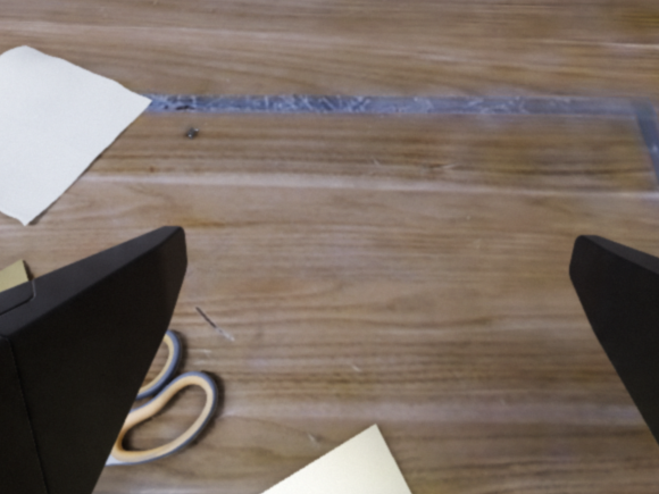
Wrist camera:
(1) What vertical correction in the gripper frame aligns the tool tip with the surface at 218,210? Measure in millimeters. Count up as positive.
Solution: -110
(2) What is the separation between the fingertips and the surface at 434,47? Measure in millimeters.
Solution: 424
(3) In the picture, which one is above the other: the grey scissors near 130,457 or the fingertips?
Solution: the fingertips
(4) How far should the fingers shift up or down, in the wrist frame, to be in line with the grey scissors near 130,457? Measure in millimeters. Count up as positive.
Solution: -213
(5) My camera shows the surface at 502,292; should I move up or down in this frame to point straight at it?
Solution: down
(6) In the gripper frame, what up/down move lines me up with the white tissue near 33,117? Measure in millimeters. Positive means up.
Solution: -48
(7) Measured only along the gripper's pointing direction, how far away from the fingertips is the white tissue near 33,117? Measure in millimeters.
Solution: 337
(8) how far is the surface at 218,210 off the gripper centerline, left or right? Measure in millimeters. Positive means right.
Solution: -108
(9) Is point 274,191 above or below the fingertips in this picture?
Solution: above
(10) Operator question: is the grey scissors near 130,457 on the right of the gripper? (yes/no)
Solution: no
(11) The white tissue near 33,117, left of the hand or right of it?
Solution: left
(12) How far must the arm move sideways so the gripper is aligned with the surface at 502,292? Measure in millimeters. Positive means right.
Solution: 114
